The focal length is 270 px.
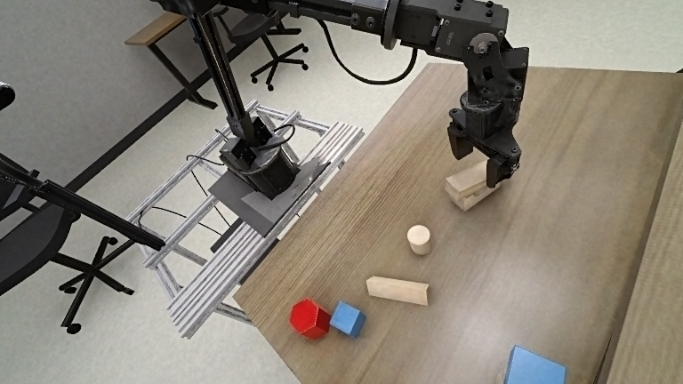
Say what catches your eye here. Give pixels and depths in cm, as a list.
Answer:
- short wooden cylinder [418,233]: 35.9 cm
- blue cube [350,325]: 32.4 cm
- long wooden block [464,188]: 35.4 cm

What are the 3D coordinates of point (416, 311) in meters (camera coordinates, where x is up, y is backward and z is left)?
(-0.145, -0.333, -0.091)

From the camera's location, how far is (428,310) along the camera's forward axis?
329 millimetres

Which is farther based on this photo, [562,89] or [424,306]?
[562,89]

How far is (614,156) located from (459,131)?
0.712ft

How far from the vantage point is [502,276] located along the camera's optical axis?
0.32 m

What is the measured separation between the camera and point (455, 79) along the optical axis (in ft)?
1.83

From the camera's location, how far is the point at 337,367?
32.9cm

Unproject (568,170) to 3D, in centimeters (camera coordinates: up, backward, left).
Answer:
(2.9, -36.6, -30.3)

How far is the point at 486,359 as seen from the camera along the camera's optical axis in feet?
0.93

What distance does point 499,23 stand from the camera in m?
0.20

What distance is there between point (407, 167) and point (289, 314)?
0.30m

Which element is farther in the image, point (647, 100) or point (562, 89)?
point (562, 89)

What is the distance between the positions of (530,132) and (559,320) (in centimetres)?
27.3

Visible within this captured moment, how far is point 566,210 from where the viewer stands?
33.8 cm

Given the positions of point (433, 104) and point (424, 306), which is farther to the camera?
point (433, 104)

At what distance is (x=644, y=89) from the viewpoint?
1.293 feet

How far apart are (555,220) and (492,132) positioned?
148 millimetres
